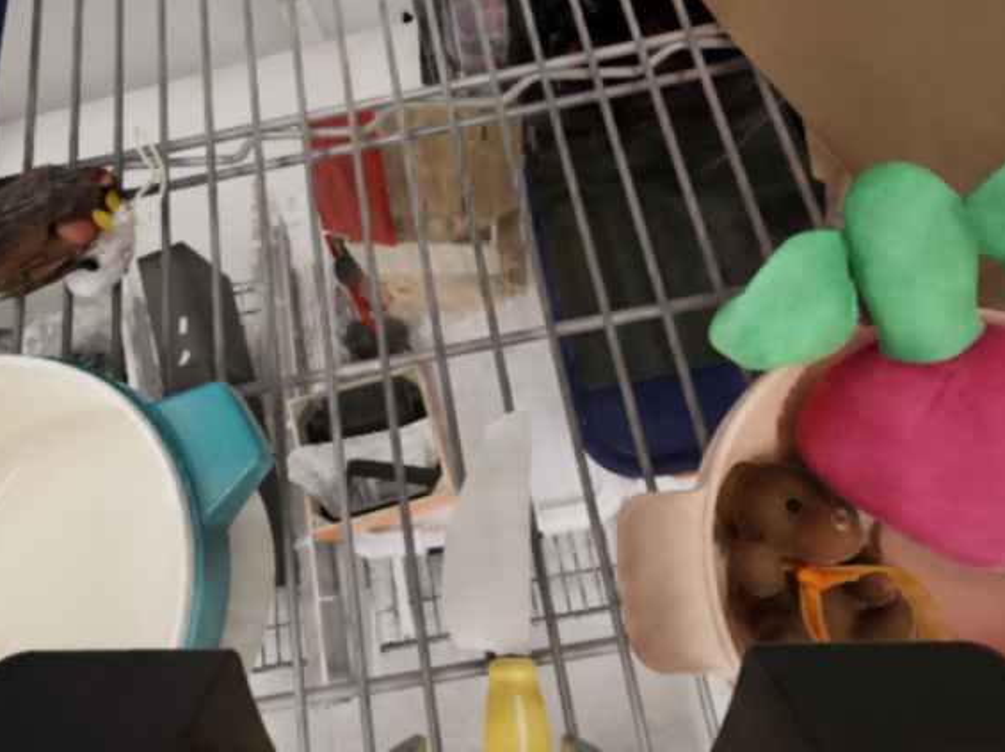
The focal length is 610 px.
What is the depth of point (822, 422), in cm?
15.4
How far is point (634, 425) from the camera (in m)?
0.199
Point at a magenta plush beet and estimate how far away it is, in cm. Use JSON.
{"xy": [893, 415], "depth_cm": 13.6}
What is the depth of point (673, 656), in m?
0.132
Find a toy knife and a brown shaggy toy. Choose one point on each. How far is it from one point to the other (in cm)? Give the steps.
Toy knife: at (488, 505), depth ≈ 19.2 cm
Brown shaggy toy: at (43, 224), depth ≈ 19.8 cm
Offset in the image plane ≈ 17.0 cm
Depth offset = 19.8 - 19.2 = 0.6 cm
Total distance = sqrt(offset in the image plane^2 + depth offset^2) = sqrt(17.0^2 + 0.6^2) = 17.0 cm
